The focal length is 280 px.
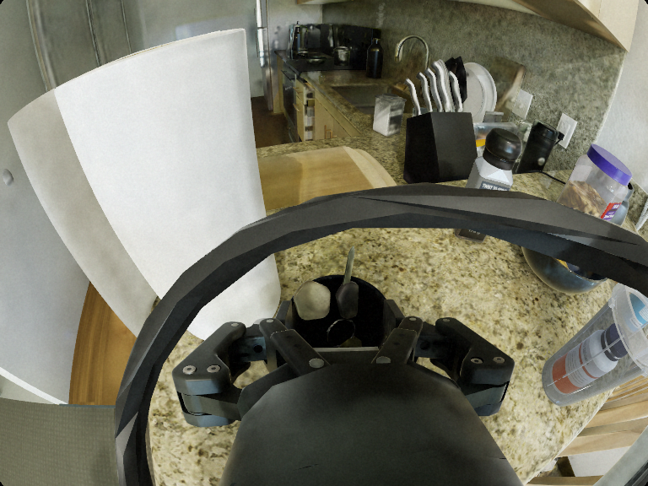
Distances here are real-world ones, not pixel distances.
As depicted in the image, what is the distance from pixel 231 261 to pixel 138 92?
0.389 feet

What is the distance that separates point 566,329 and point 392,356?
376 millimetres

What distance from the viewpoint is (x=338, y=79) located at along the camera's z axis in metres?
1.503

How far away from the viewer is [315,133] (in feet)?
5.852

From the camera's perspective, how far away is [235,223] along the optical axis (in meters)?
0.189

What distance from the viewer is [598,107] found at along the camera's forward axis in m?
0.483

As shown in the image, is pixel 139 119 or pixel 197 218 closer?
pixel 139 119

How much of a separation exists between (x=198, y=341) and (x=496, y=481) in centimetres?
31.7

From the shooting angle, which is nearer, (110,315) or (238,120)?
(238,120)

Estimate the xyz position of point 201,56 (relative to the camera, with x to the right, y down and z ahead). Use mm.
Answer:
(-61, -93, 107)

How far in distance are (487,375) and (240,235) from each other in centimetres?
10.7

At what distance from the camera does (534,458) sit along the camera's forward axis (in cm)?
17.2

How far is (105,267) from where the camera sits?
0.218 metres

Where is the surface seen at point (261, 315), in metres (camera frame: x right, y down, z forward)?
(-0.065, 0.076, 0.279)

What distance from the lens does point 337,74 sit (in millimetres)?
1613

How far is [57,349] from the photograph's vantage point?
95.3 centimetres
